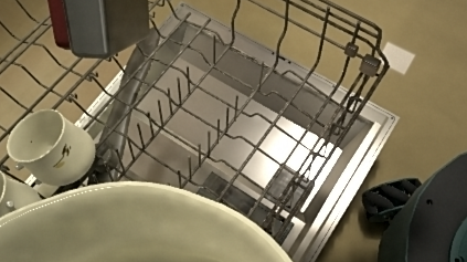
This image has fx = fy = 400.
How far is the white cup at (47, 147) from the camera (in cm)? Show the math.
Actual span ~ 8.7 cm
Endpoints: (16, 125), (84, 174)
Apparent span = sqrt((84 - 16)**2 + (174 - 125)**2) = 84 px
Depth = focal length * actual span / apparent span = 400 * 8.7 / 84 = 41.4 cm
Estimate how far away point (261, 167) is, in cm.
85.9
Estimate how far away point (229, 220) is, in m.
0.06
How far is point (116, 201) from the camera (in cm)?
6.7
